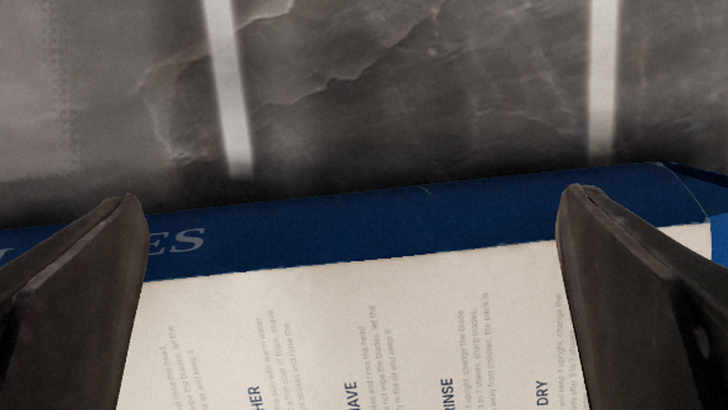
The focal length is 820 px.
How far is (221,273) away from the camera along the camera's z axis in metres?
0.178

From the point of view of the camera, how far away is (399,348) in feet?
0.613

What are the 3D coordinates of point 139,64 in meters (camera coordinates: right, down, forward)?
(-0.052, -0.032, 0.190)

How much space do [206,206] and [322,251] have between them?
4.1cm

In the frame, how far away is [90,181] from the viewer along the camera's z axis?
0.666ft

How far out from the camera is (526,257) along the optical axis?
0.578 feet

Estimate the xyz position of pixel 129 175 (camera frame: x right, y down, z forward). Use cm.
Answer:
(-5.7, -0.7, 20.2)

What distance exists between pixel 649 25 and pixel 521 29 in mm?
30

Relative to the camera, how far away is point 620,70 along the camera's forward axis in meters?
0.191

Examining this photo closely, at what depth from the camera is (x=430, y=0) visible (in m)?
0.183

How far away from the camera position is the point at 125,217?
5.43 inches

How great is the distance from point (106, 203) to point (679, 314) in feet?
0.304

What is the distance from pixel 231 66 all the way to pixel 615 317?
10.8cm

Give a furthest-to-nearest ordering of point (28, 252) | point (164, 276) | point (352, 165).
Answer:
point (352, 165) > point (164, 276) > point (28, 252)

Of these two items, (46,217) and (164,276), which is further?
(46,217)

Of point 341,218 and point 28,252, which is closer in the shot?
point 28,252

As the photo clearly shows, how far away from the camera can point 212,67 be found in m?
0.190

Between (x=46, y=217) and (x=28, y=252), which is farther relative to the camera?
(x=46, y=217)

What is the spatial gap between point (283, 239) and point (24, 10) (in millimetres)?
77

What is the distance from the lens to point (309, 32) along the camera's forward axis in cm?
18.7

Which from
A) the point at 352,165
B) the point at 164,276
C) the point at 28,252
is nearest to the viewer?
the point at 28,252

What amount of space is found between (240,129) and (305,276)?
42 millimetres

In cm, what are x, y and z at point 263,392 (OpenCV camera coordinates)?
(-2.3, 4.3, 19.2)
